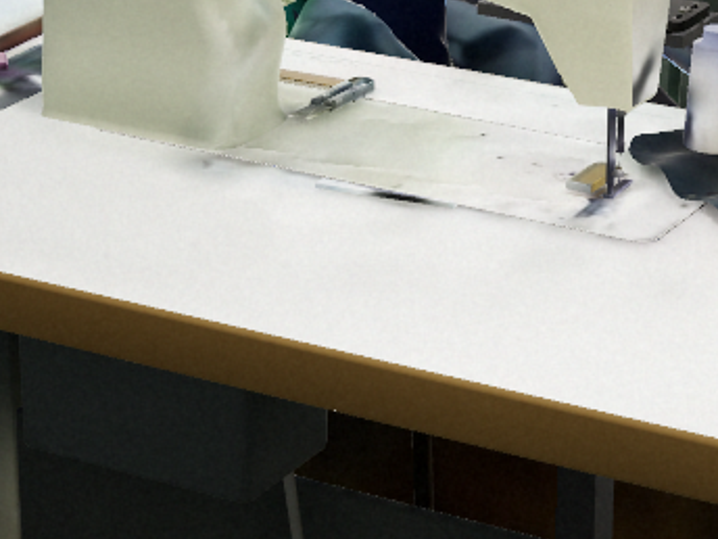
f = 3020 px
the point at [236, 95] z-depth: 2.48 m.
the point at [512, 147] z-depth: 2.48 m.
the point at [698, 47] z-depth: 2.41 m.
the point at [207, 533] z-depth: 2.54 m.
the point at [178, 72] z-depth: 2.48 m.
